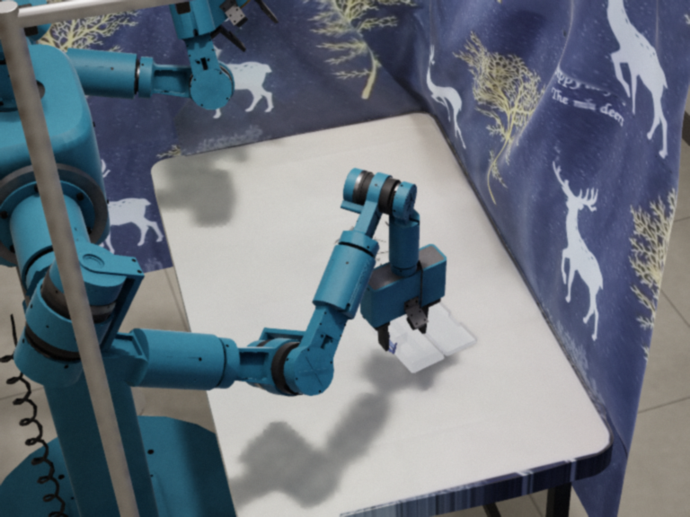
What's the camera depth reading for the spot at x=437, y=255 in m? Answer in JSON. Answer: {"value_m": 2.1}
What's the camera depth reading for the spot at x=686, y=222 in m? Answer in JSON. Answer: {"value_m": 3.7}
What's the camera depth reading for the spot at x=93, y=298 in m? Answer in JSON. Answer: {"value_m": 1.7}
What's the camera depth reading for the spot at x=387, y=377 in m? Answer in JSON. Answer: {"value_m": 2.2}
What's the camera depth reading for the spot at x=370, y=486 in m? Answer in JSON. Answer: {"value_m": 2.1}
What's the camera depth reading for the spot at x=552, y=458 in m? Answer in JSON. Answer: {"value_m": 2.1}
